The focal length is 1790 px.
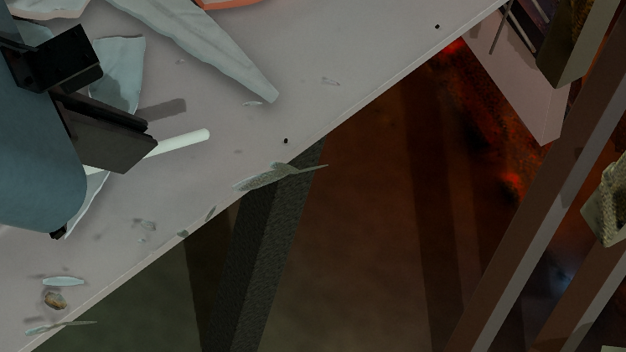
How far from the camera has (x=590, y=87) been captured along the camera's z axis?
1.429 metres

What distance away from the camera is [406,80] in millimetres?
2078

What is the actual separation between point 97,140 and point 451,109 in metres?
1.096

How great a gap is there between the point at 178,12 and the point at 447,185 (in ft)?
2.944

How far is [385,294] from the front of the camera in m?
1.928

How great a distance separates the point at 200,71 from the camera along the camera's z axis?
45.34 inches

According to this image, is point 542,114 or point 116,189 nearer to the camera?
point 116,189

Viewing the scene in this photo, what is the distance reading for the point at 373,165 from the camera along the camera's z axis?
2010mm

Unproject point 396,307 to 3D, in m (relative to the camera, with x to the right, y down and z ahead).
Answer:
(0.090, 0.140, 1.923)

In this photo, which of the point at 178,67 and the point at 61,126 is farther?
the point at 178,67

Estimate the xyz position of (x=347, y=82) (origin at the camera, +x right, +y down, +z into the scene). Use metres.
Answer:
(0.022, -0.061, 1.166)

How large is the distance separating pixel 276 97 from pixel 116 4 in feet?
0.411

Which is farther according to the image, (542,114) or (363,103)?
(542,114)

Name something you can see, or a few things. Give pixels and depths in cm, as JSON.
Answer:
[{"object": "off-white stick", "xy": [190, 137], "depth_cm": 107.2}, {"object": "leaf-shaped cutout", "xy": [207, 35], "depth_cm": 114.6}]

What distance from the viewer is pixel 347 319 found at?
1.905 meters

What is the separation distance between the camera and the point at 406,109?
6.749 ft

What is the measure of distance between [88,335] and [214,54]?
0.763 m

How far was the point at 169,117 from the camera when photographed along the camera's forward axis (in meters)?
1.130
